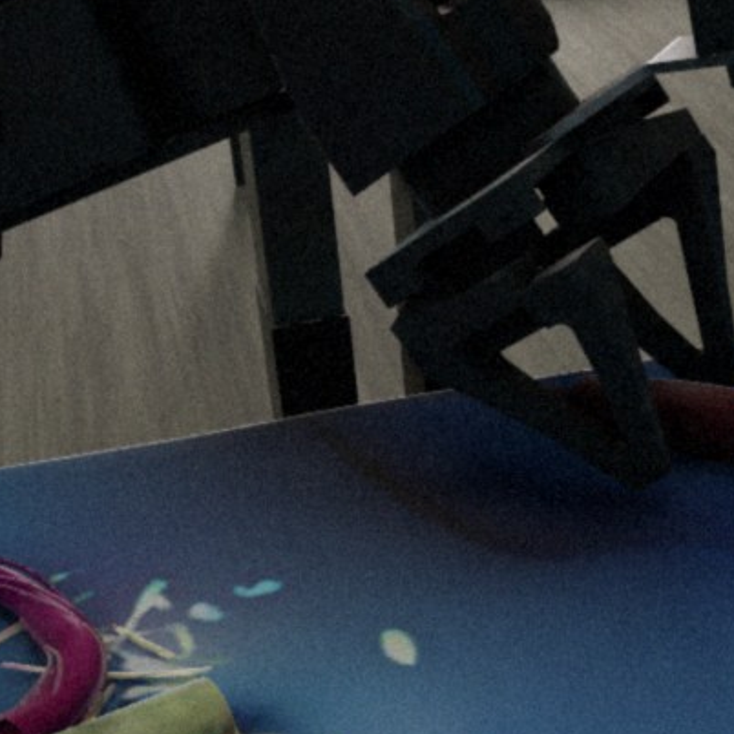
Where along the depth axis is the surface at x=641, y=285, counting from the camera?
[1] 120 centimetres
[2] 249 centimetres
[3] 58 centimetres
[2] 249 centimetres

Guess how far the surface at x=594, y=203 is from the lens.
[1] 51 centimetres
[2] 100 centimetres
[1] 51 centimetres

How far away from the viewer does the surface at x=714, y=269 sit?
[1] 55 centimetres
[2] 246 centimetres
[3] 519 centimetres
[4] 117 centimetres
[1] 55 centimetres

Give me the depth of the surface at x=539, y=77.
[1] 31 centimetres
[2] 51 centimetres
[2] 51 centimetres

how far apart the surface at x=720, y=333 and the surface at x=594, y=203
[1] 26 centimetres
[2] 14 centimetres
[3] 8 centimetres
[3] 8 centimetres

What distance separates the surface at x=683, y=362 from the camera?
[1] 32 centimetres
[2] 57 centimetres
[2] 57 centimetres

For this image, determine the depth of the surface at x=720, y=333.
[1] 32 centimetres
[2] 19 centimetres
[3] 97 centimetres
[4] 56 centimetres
[4] 56 centimetres

